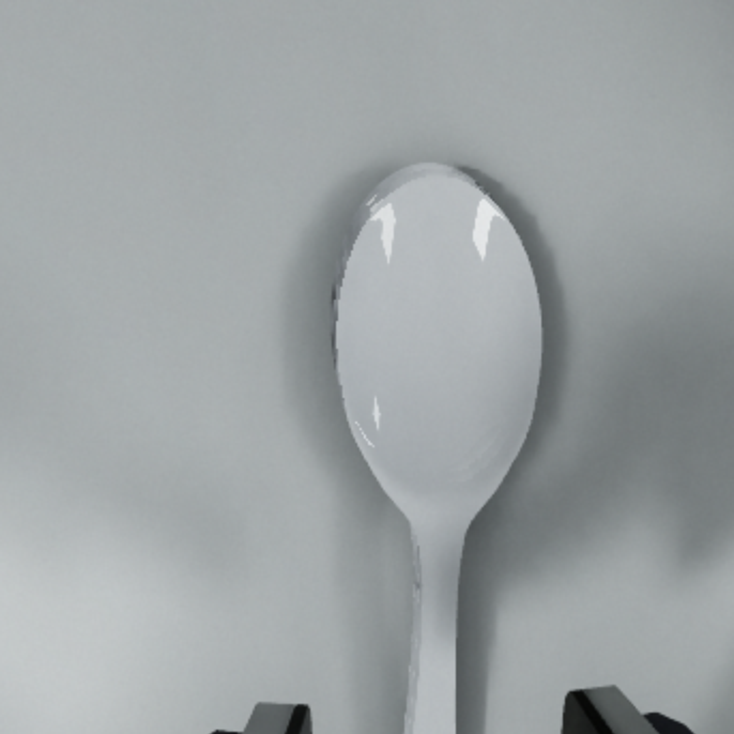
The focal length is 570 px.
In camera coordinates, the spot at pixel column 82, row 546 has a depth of 11 centimeters.
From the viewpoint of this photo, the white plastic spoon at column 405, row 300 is 11 centimeters away.
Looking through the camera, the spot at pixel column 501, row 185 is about 11 centimeters away.
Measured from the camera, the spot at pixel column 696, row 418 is 11 centimeters away.
